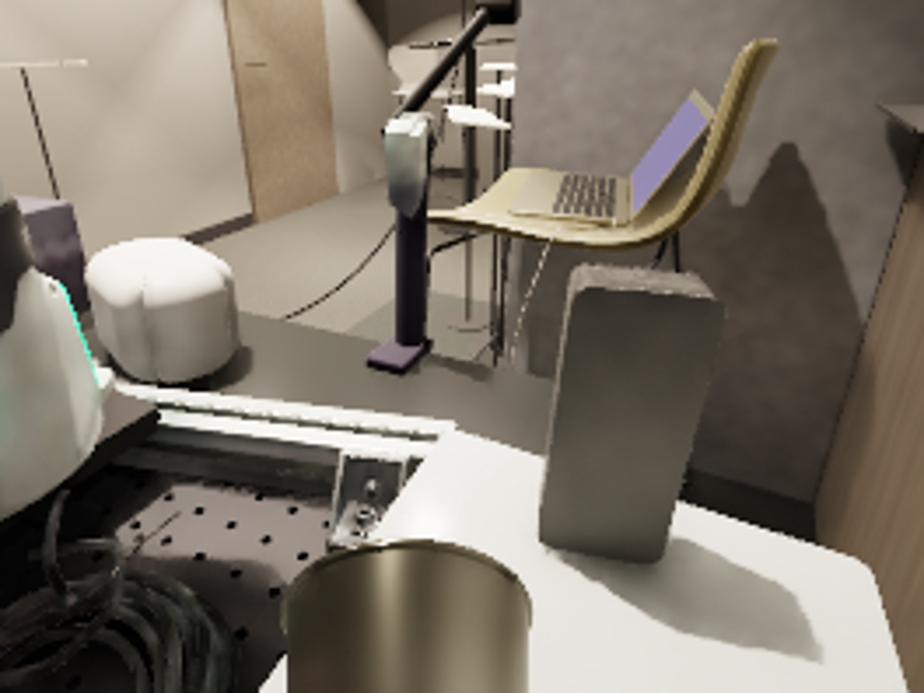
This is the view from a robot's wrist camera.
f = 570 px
Query: What would you say the width of the white rounded container at pixel (180, 334) is in millimeters? Format: JSON
Result: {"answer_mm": 129}
Query: Which is farther away in this picture, the white rounded container at pixel (180, 334) or the grey rectangular block at pixel (610, 330)? Format: JSON
Result: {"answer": "white rounded container"}
